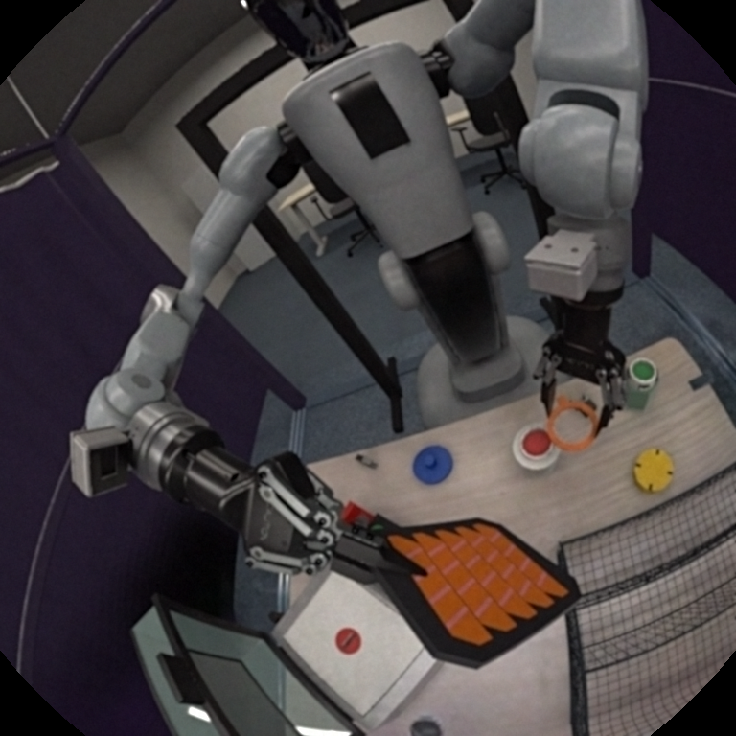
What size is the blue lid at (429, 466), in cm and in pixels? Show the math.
Physical size ≈ 6.9 cm
Opposite edges: (414, 474), (451, 455)
Apparent size = √((451 - 414)² + (474 - 455)²) = 42 px
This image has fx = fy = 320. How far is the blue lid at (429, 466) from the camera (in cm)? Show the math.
Distance = focal length · physical size / apparent size = 320 · 6.9 / 42 = 52.6 cm
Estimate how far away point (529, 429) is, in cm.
39.9
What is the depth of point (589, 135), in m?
0.133
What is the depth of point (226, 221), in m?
0.484
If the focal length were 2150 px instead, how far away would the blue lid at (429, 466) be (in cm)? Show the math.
Distance = focal length · physical size / apparent size = 2150 · 6.9 / 42 = 353.2 cm
